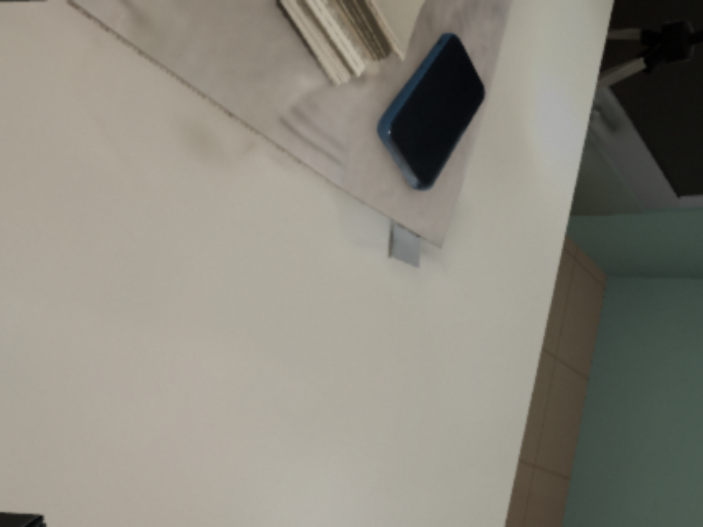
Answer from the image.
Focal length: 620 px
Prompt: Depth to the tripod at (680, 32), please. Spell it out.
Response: Ninety-seven centimetres.

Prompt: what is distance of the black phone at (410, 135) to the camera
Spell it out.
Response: Fifty-five centimetres.

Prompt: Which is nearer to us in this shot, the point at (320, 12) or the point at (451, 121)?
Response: The point at (320, 12).

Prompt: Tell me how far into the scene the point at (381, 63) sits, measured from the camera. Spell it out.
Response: Fifty-three centimetres.

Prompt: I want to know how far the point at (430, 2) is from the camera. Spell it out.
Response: Fifty-eight centimetres.

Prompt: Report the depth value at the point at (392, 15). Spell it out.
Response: Forty-six centimetres.

